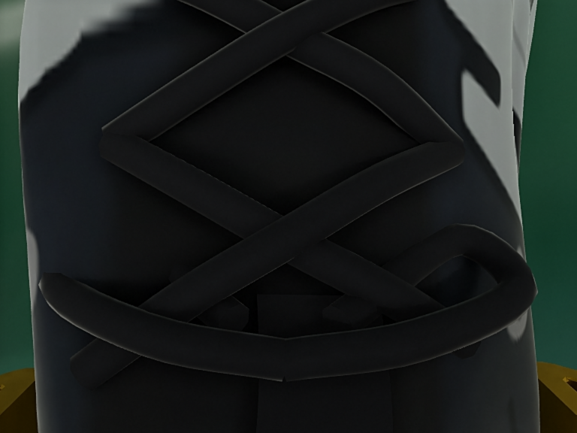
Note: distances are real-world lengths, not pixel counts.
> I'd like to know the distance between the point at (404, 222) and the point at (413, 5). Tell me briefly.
2.5cm
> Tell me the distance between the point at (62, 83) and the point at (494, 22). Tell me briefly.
~5.0cm
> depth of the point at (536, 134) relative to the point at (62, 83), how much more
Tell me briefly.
10.9cm behind.
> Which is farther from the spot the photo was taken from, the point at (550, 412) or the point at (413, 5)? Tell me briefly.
The point at (550, 412).
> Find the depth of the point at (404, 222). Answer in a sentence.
Its depth is about 5.3cm.
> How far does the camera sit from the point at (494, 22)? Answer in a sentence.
The depth is 7.0cm.
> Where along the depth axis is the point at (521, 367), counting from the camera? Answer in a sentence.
It's 6.4cm away.
